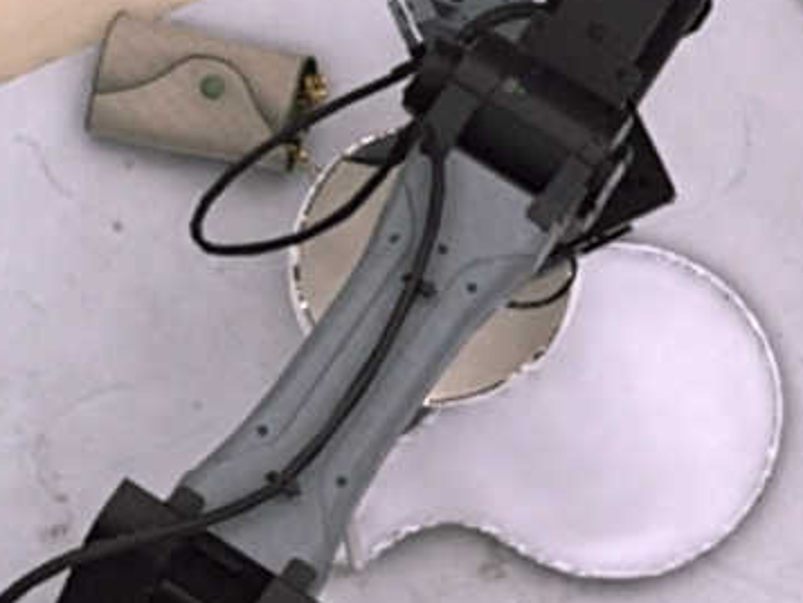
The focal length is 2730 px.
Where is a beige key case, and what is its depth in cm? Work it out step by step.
Location: (142, 91)
Endpoints: (194, 152), (220, 38)
Size in the image = √((220 - 194)² + (152 - 38)²) = 117 px
Physical size ≈ 6.1 cm
Distance from the camera = focal length × physical size / size in the image = 2730 × 6.1 / 117 = 142.3 cm
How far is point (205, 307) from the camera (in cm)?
141.0
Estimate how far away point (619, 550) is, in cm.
137.6
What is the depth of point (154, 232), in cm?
141.5
